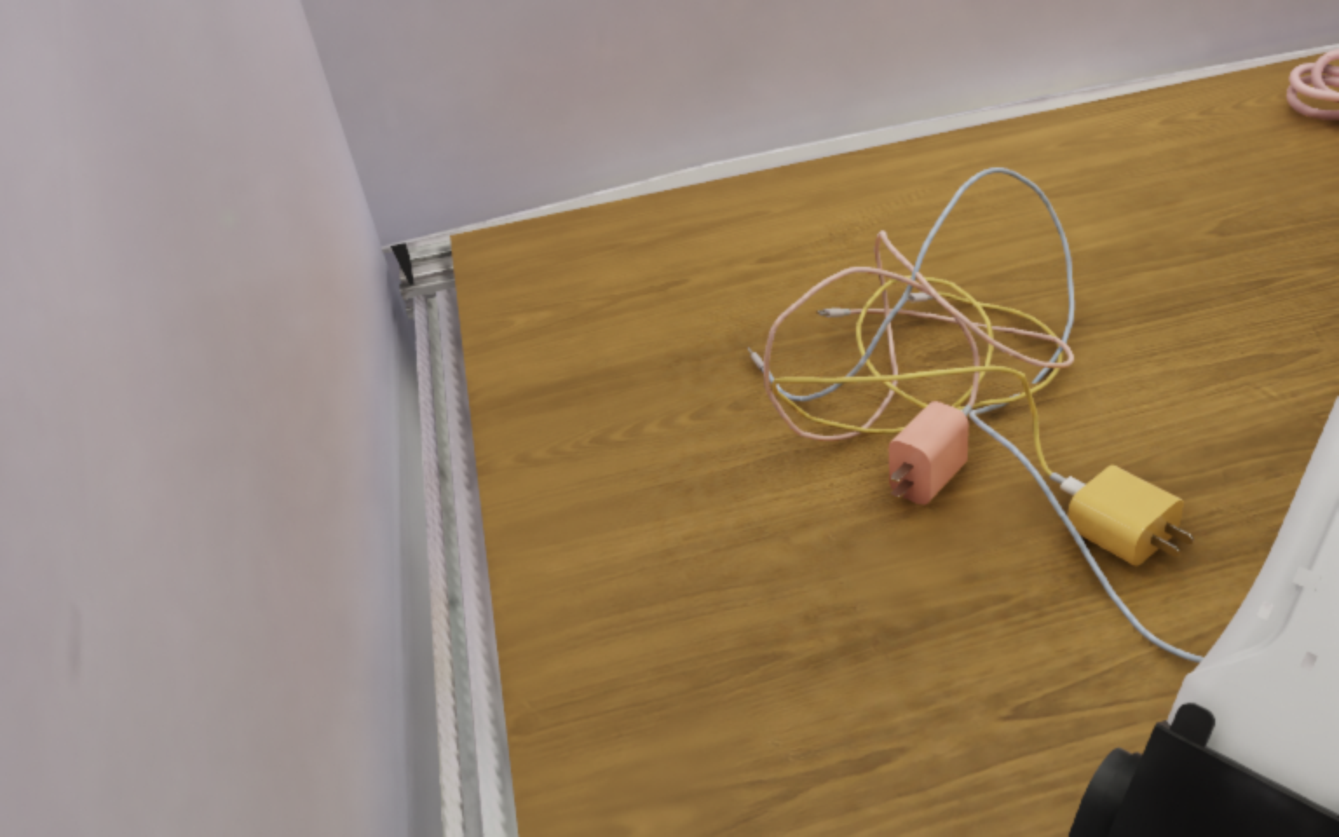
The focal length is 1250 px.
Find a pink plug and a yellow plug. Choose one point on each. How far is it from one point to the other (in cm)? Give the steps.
Pink plug: at (921, 452), depth: about 70.5 cm
Yellow plug: at (1113, 496), depth: about 67.8 cm
Gap across the image: about 10.1 cm
Depth gap = 70.5 - 67.8 = 2.7 cm
Straight-line distance = sqrt(gap across the image^2 + depth gap^2) = sqrt(10.1^2 + 2.7^2) = 10.5 cm
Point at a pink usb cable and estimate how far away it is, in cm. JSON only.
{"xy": [905, 262], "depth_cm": 74.1}
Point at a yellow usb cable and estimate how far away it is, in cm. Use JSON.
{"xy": [790, 379], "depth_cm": 69.3}
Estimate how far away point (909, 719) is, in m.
0.615
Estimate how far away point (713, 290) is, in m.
0.939
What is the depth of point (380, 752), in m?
0.637
